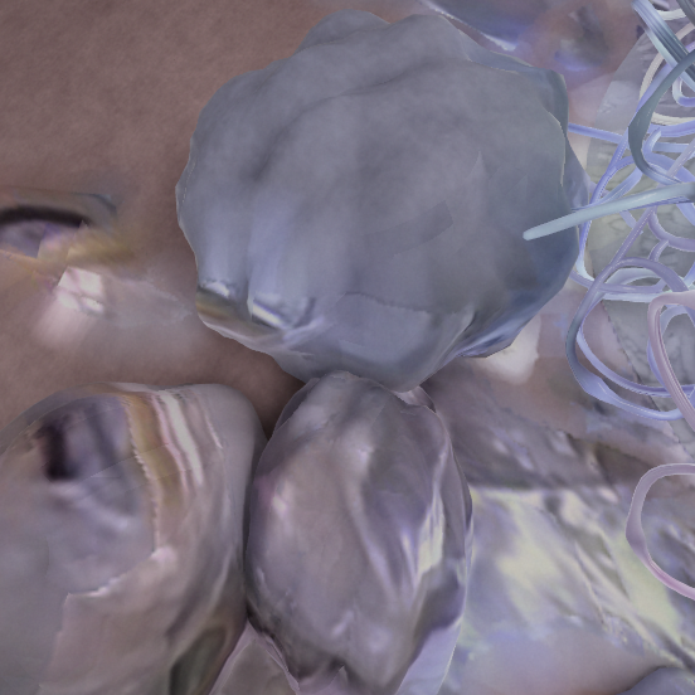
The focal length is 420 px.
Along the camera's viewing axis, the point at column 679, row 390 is 14.5 centimeters out.
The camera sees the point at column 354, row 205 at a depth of 15.3 centimeters.
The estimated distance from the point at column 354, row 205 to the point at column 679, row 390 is 13.5 centimeters.
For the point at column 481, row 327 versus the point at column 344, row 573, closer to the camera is the point at column 344, row 573.
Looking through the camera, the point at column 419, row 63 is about 16.1 centimeters away.
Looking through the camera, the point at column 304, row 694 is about 16.3 centimeters away.
